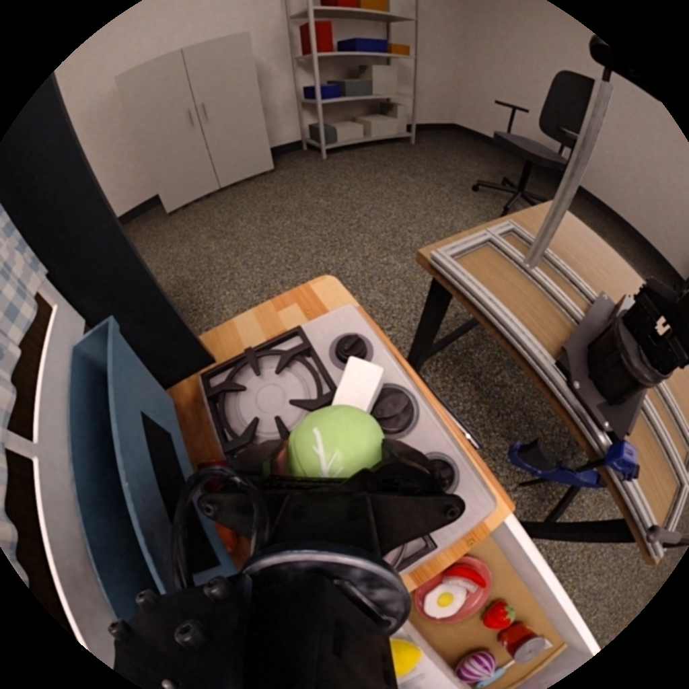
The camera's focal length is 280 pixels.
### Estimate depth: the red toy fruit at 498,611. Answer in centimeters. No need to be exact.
~18 centimeters.

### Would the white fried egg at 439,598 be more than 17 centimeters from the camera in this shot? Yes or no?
Yes.

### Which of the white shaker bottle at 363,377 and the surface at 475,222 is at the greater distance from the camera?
The surface at 475,222.

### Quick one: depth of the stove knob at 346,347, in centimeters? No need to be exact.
~28 centimeters.

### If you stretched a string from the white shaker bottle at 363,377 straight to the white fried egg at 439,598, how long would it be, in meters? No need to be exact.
~0.29 meters.

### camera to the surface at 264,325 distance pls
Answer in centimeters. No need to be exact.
~35 centimeters.

